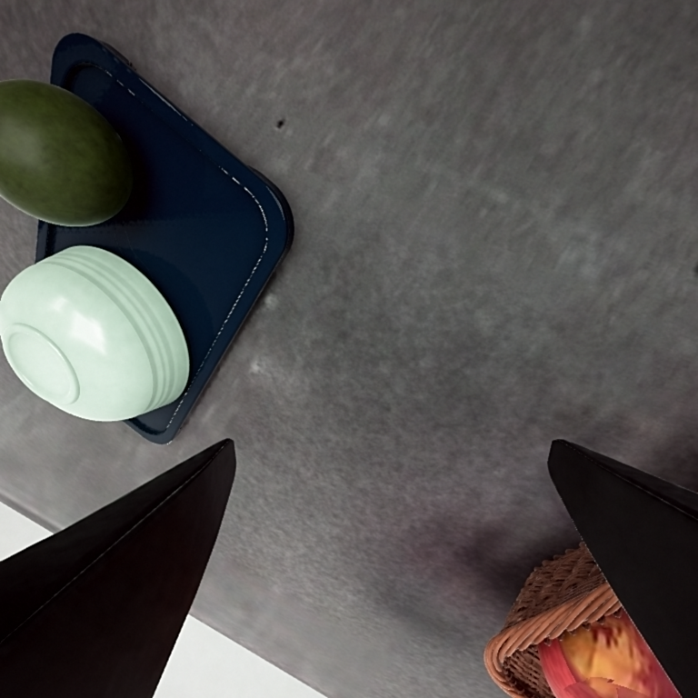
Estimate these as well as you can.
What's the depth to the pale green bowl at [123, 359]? That's 212mm.
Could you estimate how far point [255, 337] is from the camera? It's 236mm away.
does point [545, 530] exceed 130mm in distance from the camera Yes
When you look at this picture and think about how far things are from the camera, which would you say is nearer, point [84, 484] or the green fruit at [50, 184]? The green fruit at [50, 184] sits closer.
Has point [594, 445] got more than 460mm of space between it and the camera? No
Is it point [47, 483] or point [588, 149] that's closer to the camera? Point [588, 149] is nearer.
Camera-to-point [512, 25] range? I'd estimate 130mm.
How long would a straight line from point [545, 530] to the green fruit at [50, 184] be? Around 355mm.
